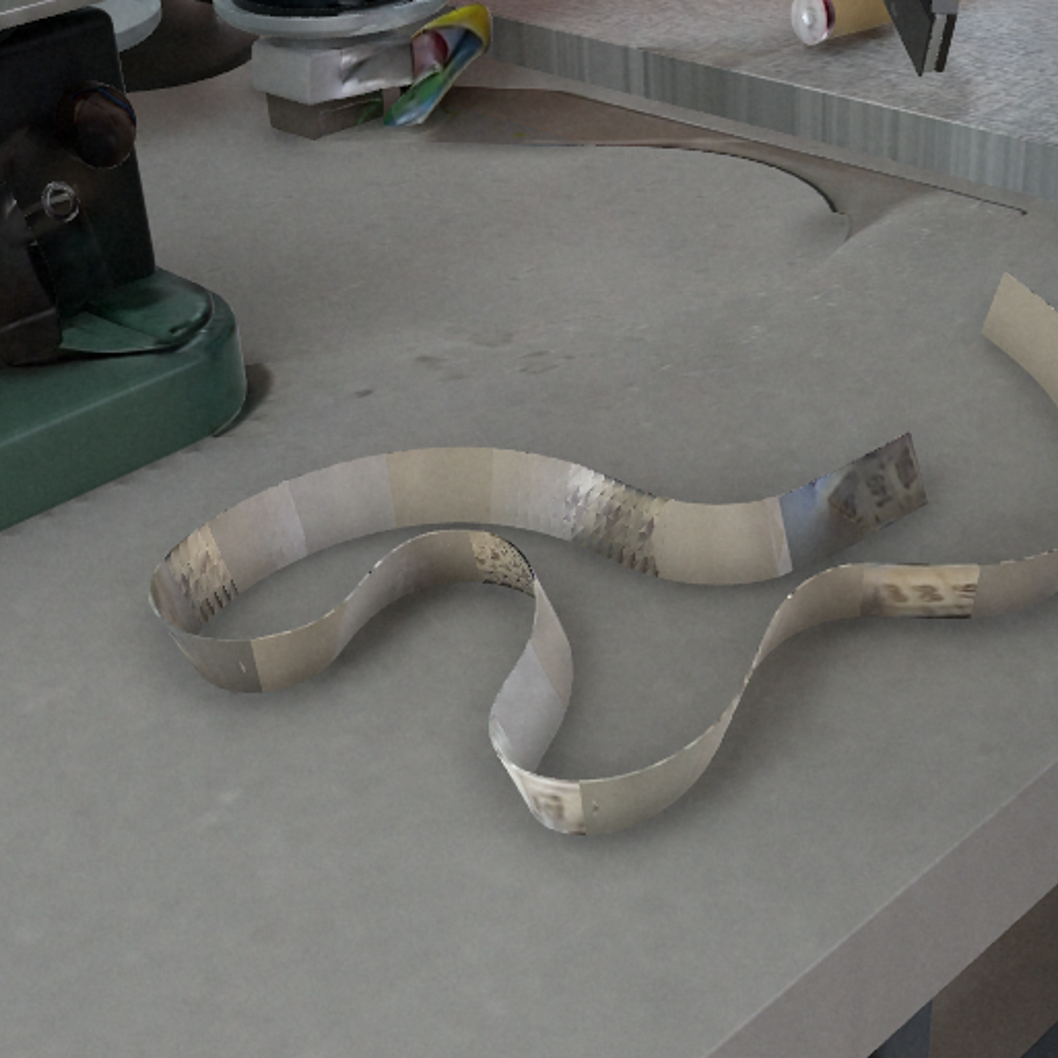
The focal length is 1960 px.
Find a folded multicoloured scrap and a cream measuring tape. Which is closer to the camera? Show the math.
Folded multicoloured scrap: pixel (434, 69), depth ≈ 65.4 cm
Cream measuring tape: pixel (731, 545), depth ≈ 39.8 cm
Compare the depths: 39.8 < 65.4
Answer: cream measuring tape
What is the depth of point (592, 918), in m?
0.32
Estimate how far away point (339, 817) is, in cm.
34.2
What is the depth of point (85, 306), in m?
0.48
